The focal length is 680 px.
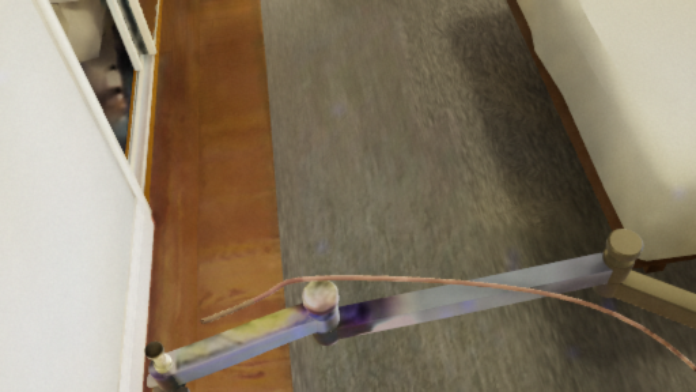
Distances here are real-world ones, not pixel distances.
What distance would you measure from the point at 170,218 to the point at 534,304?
108.5cm

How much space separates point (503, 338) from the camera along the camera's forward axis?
5.692 ft

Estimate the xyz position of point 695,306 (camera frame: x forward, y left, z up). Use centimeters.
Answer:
(58.4, -29.7, -9.5)

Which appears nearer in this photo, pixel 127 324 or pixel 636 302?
pixel 636 302

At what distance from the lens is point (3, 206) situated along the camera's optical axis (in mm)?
1174

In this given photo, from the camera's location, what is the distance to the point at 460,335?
5.737 feet

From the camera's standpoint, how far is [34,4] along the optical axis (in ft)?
4.71

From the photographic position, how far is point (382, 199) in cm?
204.0

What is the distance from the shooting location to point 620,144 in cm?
150.6

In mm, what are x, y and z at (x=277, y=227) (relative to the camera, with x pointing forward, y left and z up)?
(2011, 207, -94)

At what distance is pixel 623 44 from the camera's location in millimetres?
1586

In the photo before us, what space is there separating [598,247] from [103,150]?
1349 millimetres

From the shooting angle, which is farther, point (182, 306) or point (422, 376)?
point (182, 306)

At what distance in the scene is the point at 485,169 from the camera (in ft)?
6.83

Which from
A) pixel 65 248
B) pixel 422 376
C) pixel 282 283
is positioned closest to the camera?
pixel 282 283

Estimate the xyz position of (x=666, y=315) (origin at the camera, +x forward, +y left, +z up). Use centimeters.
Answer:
(60.2, -28.1, -10.5)

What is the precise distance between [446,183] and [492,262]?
0.30m

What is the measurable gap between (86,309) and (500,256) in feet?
3.52

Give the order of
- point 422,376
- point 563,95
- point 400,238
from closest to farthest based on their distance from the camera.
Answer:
1. point 422,376
2. point 563,95
3. point 400,238

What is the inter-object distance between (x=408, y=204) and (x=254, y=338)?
1.50 metres

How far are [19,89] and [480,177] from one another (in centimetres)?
128.7

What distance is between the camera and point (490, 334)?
1745 mm

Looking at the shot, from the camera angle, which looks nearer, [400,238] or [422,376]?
[422,376]
